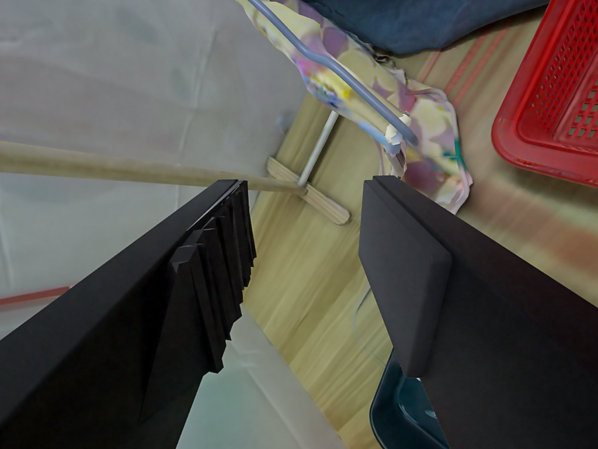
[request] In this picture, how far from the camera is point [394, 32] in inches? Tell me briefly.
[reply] From the lens, point [394, 32] is about 13.5 inches away.
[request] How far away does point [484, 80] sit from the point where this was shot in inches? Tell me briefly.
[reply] The camera's distance to point [484, 80] comes out to 12.2 inches.
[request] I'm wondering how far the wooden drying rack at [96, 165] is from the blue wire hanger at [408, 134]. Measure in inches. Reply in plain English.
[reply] Straight-line distance, the blue wire hanger at [408, 134] to the wooden drying rack at [96, 165]: 9.4 inches.
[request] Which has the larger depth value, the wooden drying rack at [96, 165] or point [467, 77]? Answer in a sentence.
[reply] Measured from the camera, the farther of the wooden drying rack at [96, 165] and point [467, 77] is point [467, 77].
